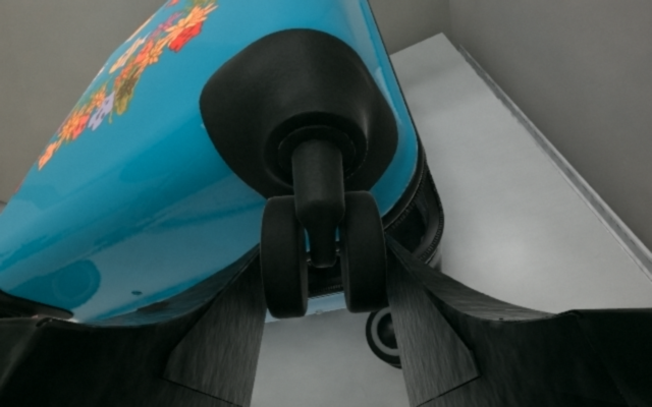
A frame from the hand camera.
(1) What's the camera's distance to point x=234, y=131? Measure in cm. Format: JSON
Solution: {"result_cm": 13.2}
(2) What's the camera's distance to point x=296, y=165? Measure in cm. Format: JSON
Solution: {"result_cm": 11.9}
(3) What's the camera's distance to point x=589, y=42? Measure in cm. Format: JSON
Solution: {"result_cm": 28.3}
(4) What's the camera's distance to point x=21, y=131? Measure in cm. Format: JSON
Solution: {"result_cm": 65.1}
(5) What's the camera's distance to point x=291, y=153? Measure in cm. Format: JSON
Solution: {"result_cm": 12.7}
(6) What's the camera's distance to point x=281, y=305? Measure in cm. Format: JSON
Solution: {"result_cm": 11.5}
